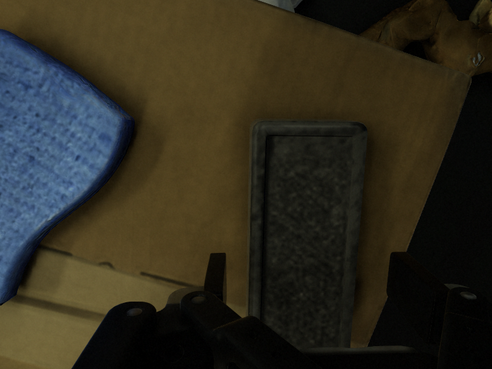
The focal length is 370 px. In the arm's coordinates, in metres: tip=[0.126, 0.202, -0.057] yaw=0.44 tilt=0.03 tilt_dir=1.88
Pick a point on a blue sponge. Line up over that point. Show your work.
Blue sponge: at (13, 148)
Where the gripper would land: (296, 246)
Offset right in the picture ~ -0.132 m
Offset up in the picture ~ 0.053 m
Picture right, in the arm's axes = (cos(yaw), sin(yaw)) = (cos(0.44), sin(0.44)) = (0.905, 0.426)
Picture up, in the arm's axes = (-sin(yaw), cos(yaw)) = (-0.426, 0.905)
Move = offset right * picture right + offset up * picture up = -0.132 * (0.905, 0.426) + 0.053 * (-0.426, 0.905) = (-0.142, -0.008) m
Target = tip + move = (0.126, 0.202) + (-0.142, -0.008) = (-0.016, 0.194) m
Length of the move = sqrt((-0.142)**2 + (-0.008)**2) = 0.142 m
Lined up before moving (within 0.02 m)? 0.142 >= 0.02, so no
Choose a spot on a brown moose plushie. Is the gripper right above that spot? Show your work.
Brown moose plushie: at (470, 41)
Where the gripper would land: (296, 246)
Offset right in the picture ~ 0.218 m
Offset up in the picture ~ 0.147 m
Picture right, in the arm's axes = (cos(yaw), sin(yaw)) = (cos(0.44), sin(0.44)) = (0.905, 0.426)
Picture up, in the arm's axes = (-sin(yaw), cos(yaw)) = (-0.426, 0.905)
Move = offset right * picture right + offset up * picture up = 0.218 * (0.905, 0.426) + 0.147 * (-0.426, 0.905) = (0.135, 0.226) m
Target = tip + move = (0.126, 0.202) + (0.135, 0.226) = (0.261, 0.428) m
Length of the move = sqrt(0.135**2 + 0.226**2) = 0.263 m
Lined up (within 0.02 m)? 0.263 >= 0.02, so no
